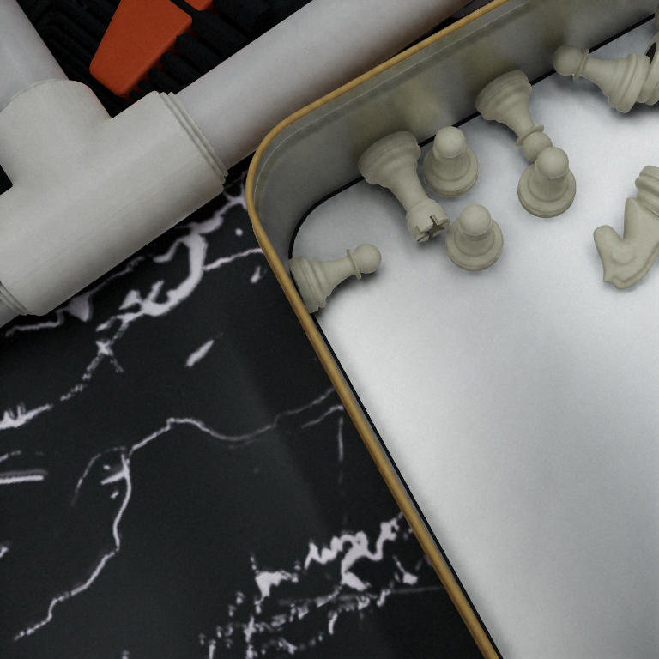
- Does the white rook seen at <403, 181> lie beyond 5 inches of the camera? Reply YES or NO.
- YES
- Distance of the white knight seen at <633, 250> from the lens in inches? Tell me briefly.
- Somewhere near 10.2 inches.
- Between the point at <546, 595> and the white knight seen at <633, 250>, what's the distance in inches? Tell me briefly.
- approx 3.7 inches
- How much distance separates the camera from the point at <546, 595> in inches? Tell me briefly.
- It's 9.9 inches away.
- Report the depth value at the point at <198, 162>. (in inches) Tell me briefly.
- Roughly 10.4 inches.
